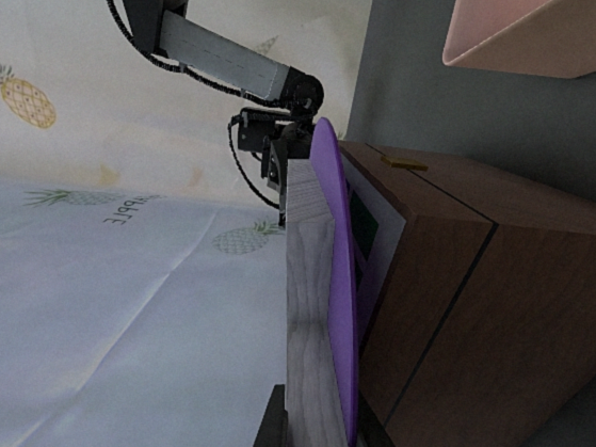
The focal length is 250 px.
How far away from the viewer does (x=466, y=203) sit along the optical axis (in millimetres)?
91

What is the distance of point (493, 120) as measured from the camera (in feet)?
0.59

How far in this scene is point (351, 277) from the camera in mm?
67

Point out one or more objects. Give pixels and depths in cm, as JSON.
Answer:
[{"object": "disc", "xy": [342, 278], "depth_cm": 7.4}, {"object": "slotted board", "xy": [313, 370], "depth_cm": 8.6}]

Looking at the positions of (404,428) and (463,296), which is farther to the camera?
(404,428)

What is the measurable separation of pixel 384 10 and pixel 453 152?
0.35 meters

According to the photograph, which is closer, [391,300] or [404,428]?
[391,300]

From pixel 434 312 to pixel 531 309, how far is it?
3.5 centimetres

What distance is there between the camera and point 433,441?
0.14m

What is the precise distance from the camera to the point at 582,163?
0.13 meters

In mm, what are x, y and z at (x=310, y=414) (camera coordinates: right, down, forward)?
(4, 55, 73)

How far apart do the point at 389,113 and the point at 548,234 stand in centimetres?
32.3

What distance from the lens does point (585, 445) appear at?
0.381 ft

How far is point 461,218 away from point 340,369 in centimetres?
5.9

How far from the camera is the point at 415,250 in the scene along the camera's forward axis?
0.262 feet

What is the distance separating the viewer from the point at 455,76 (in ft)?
0.74

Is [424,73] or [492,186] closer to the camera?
[492,186]

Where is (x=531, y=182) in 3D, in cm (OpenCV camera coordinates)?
(12.9, -2.3, 14.2)
